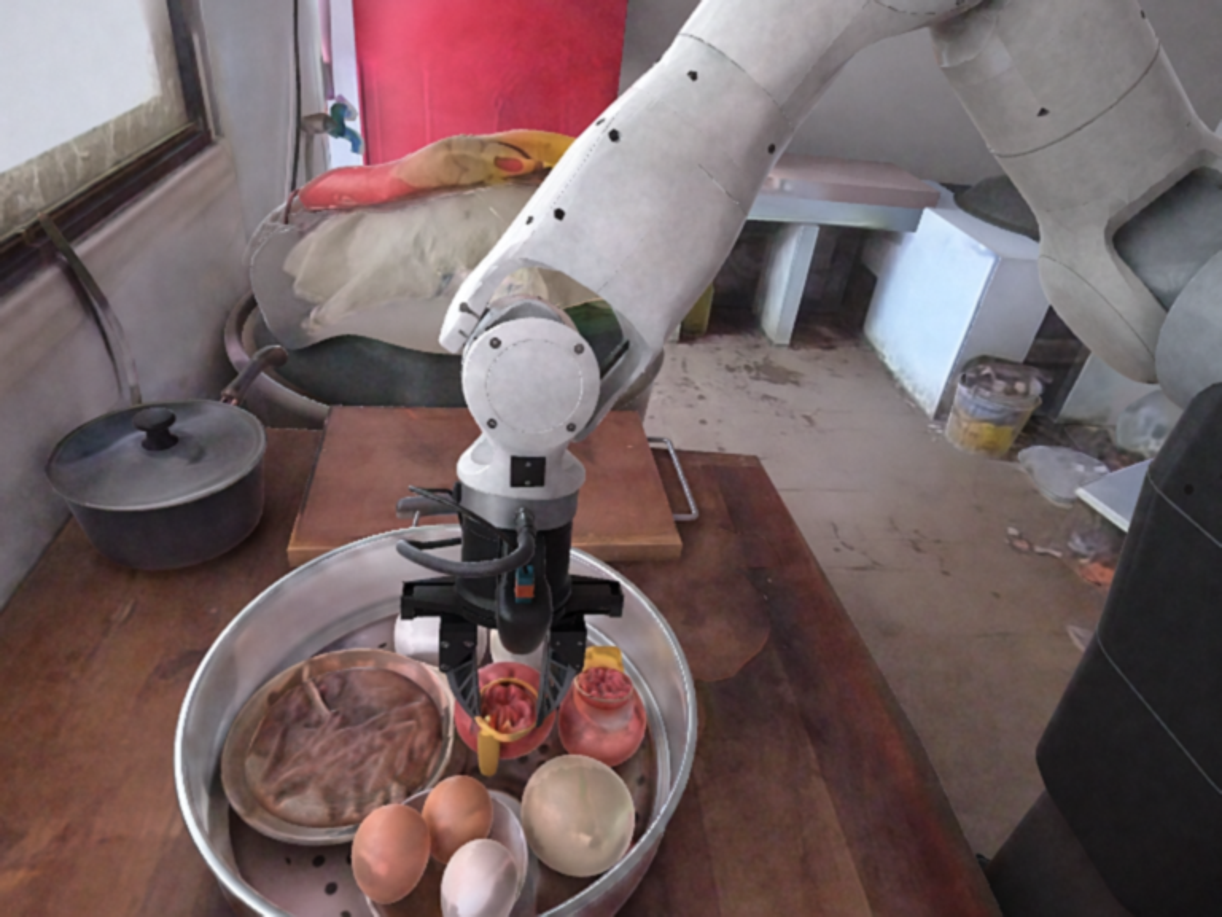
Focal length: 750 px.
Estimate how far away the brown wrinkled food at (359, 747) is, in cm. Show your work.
Actual size ≈ 13.7 cm
Opposite edges: (250, 747), (440, 747)
Apparent size = 440 - 250 = 190 px
Depth = focal length * actual size / apparent size = 750 * 13.7 / 190 = 54.1 cm
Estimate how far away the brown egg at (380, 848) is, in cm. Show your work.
Actual size ≈ 4.8 cm
Opposite edges: (354, 835), (424, 870)
Apparent size = sqrt((424 - 354)^2 + (870 - 835)^2) = 78 px
Depth = focal length * actual size / apparent size = 750 * 4.8 / 78 = 46.2 cm
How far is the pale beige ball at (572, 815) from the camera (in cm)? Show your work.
Actual size ≈ 7.9 cm
Opposite edges: (520, 815), (634, 815)
Apparent size = 634 - 520 = 114 px
Depth = focal length * actual size / apparent size = 750 * 7.9 / 114 = 52.0 cm
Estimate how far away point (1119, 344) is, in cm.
47.7
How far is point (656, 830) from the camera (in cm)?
46.9
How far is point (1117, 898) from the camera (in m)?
0.48
